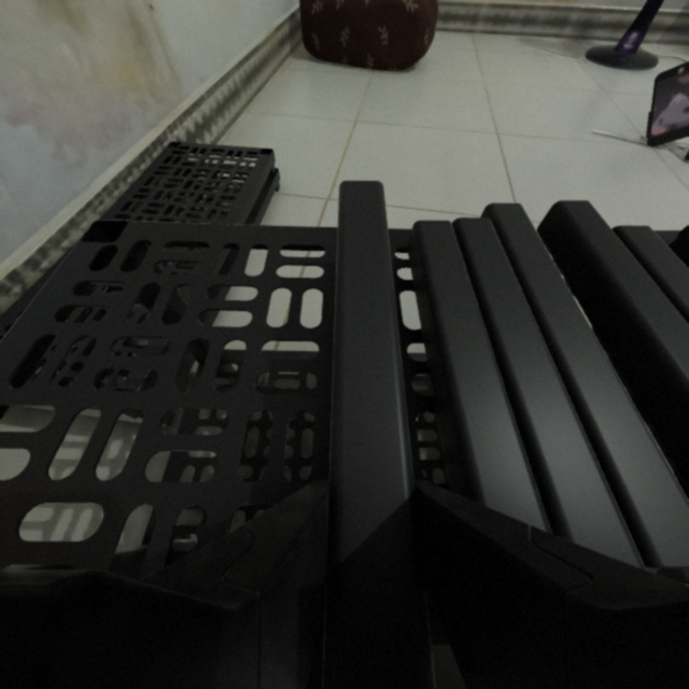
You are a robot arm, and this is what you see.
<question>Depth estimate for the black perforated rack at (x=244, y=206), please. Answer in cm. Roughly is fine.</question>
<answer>47 centimeters</answer>
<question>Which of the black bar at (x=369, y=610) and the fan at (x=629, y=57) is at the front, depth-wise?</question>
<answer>the black bar</answer>
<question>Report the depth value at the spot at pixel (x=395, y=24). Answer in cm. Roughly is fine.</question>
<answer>93 centimeters</answer>
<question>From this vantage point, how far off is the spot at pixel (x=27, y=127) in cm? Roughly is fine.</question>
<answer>36 centimeters</answer>
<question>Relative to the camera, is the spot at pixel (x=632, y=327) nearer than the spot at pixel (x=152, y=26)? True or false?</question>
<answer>true</answer>
